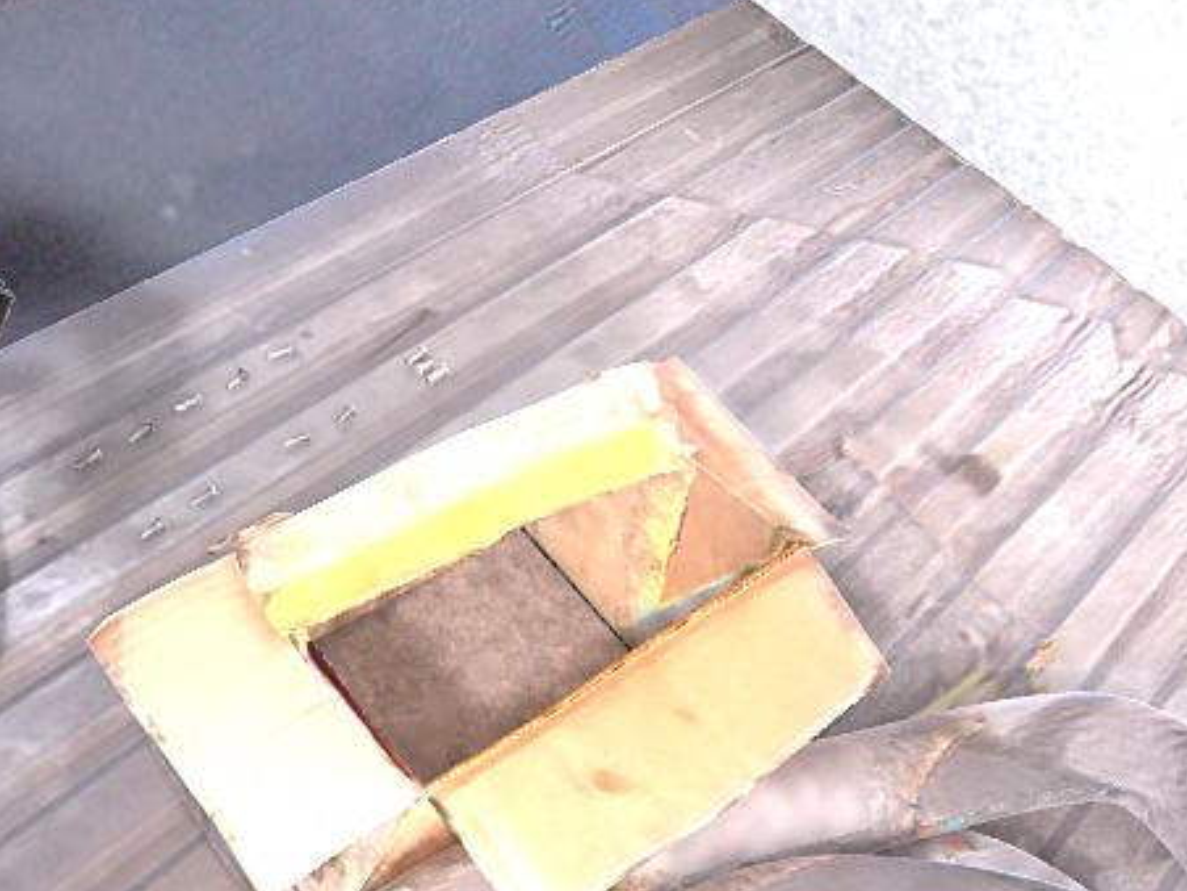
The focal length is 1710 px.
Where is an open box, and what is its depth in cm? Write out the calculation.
Pixel: (269, 679)
Endpoints: (386, 468), (648, 861)
Span in pixels = √((648 − 386)² + (861 − 468)²) = 472 px
True span ≈ 30.4 cm
Depth = focal length × true span ÷ span in pixels = 1710 × 30.4 ÷ 472 = 110.1 cm
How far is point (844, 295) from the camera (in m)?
1.834
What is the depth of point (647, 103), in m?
2.000
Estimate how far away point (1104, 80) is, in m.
1.942
